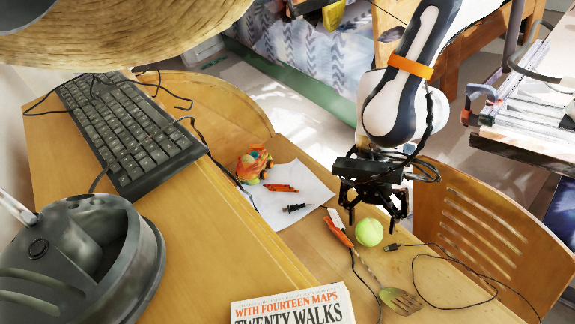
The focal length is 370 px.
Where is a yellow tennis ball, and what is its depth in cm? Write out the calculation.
Position in the image: (370, 226)
Endpoints: (359, 222), (379, 242)
Span in the image = sqrt((379 - 359)**2 + (242 - 222)**2) = 28 px
Real span ~ 6.0 cm
Distance from the camera = focal length * real span / span in the image = 370 * 6.0 / 28 = 79.3 cm
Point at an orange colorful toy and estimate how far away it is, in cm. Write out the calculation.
Position in the image: (260, 157)
Endpoints: (235, 174), (270, 154)
Span in the image = sqrt((270 - 235)**2 + (174 - 154)**2) = 40 px
Real span ~ 11.7 cm
Distance from the camera = focal length * real span / span in the image = 370 * 11.7 / 40 = 108.2 cm
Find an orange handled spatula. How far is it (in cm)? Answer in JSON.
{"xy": [393, 292], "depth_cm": 73.0}
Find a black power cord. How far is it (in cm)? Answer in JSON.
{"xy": [186, 116], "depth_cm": 56.1}
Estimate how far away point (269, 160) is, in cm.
107.1
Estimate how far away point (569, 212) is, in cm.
99.7
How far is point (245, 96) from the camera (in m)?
1.059
